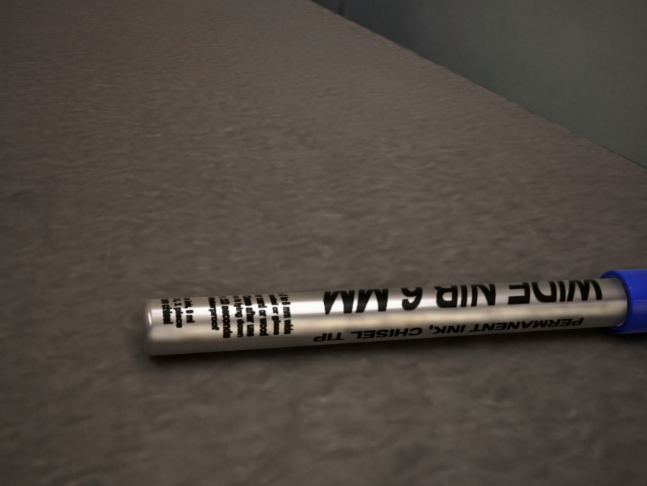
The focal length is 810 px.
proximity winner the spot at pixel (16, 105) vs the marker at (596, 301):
marker at (596, 301)
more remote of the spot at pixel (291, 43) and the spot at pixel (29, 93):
spot at pixel (291, 43)
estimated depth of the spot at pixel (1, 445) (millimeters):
156
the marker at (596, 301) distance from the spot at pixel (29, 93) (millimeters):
231
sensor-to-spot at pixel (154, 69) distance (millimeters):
369
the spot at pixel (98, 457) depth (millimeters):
157
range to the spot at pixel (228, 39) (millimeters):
428
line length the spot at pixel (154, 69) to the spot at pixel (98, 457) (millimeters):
246
